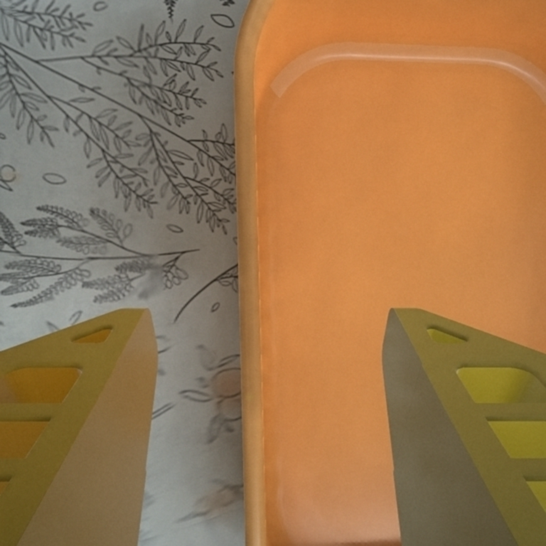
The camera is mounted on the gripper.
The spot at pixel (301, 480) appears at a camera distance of 23.6 centimeters.
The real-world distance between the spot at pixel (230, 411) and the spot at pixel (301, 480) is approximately 3.9 centimeters.
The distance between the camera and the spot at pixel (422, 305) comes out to 24.6 centimeters.
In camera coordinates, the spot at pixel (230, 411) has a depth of 23.5 centimeters.
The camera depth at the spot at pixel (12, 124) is 22.5 centimeters.
